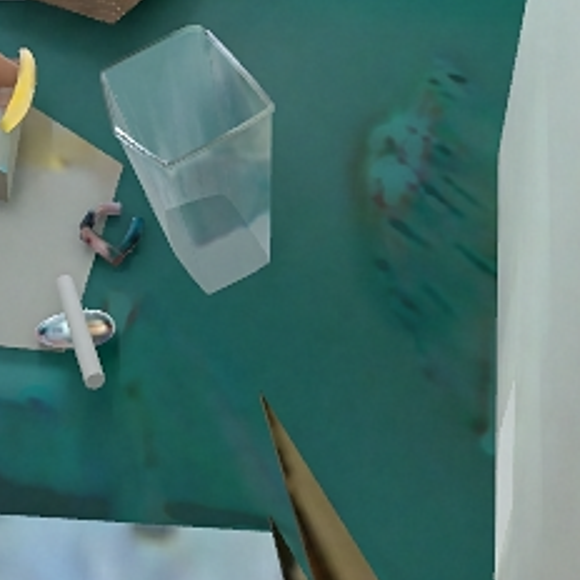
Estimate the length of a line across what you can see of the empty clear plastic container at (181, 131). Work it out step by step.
Actual span ≈ 17.6 cm
Edges: (142, 187), (272, 121)
Apparent span = √((272 - 142)² + (187 - 121)²) = 146 px
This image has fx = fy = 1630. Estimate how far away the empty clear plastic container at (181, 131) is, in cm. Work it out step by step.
Depth = focal length · actual span / apparent span = 1630 · 17.6 / 146 = 196.5 cm
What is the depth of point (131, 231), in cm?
196.9
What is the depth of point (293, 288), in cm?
191.4
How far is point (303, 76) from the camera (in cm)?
221.8
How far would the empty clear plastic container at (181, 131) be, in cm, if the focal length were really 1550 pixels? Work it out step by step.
Depth = focal length · actual span / apparent span = 1550 · 17.6 / 146 = 186.8 cm
